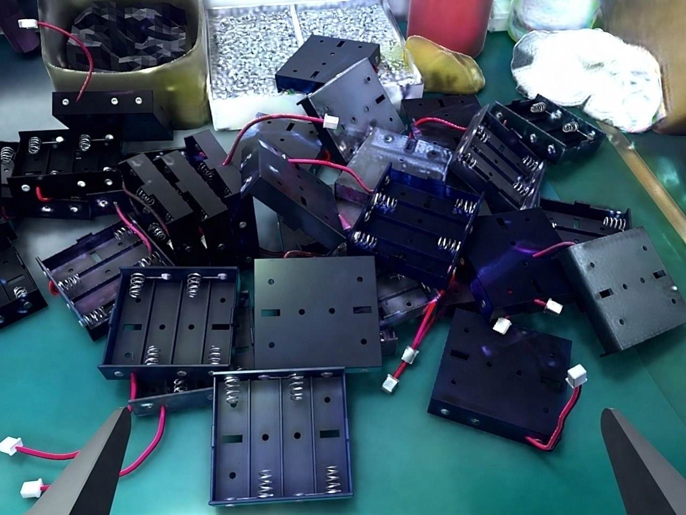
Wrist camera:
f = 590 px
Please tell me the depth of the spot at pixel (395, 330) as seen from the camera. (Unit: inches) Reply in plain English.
The spot at pixel (395, 330) appears at a camera distance of 13.1 in.
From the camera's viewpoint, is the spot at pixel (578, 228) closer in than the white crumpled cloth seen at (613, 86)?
Yes
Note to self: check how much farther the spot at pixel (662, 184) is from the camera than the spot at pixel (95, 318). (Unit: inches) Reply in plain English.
The difference in camera distance, the spot at pixel (662, 184) minus the spot at pixel (95, 318), is 3.7 in.
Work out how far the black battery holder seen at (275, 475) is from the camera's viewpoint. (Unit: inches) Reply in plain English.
The depth of the black battery holder seen at (275, 475) is 10.8 in.
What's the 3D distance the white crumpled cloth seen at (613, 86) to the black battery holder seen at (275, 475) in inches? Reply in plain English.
The white crumpled cloth seen at (613, 86) and the black battery holder seen at (275, 475) sit about 14.6 in from each other.
